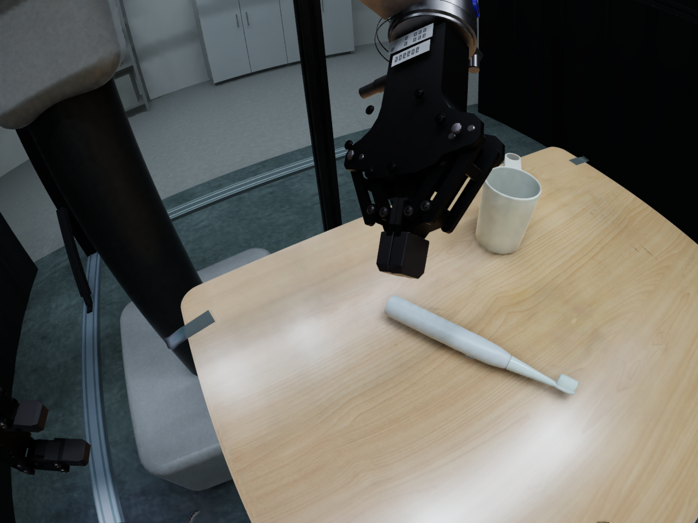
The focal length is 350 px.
Of the white electric toothbrush at (397, 308) and point (283, 521), the lower depth value goes to point (283, 521).
Seen from the camera, the white cup at (505, 207) lies at a depth of 39 cm.
The photo places point (680, 325) at a depth of 33 cm.
In the real scene, the white electric toothbrush at (397, 308) and the white cup at (505, 207) are separated by 18 cm, point to point.
Between point (409, 51) and point (159, 306), the one closer to the camera is point (409, 51).
